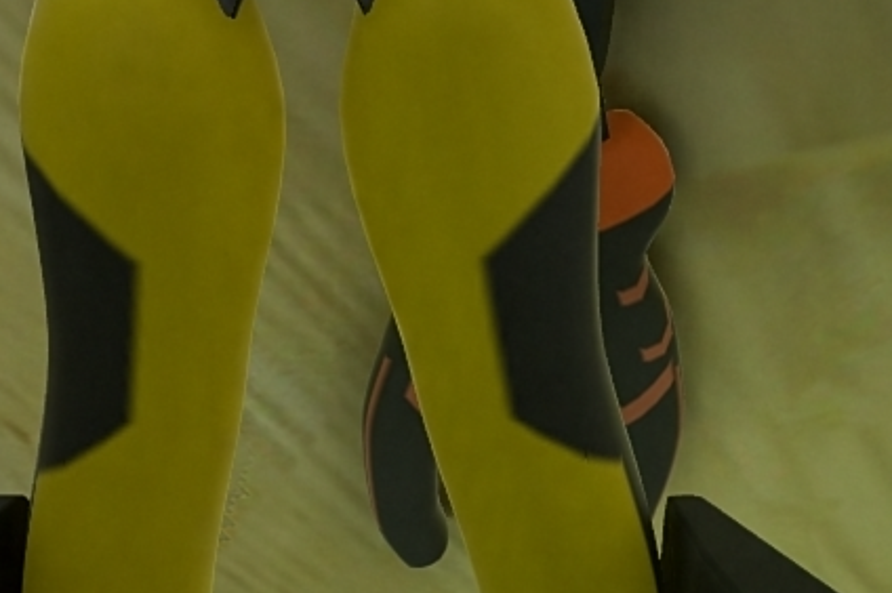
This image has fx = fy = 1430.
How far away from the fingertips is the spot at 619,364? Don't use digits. Fourteen centimetres
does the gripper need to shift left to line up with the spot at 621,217 No
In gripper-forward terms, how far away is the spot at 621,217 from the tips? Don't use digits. Twelve centimetres
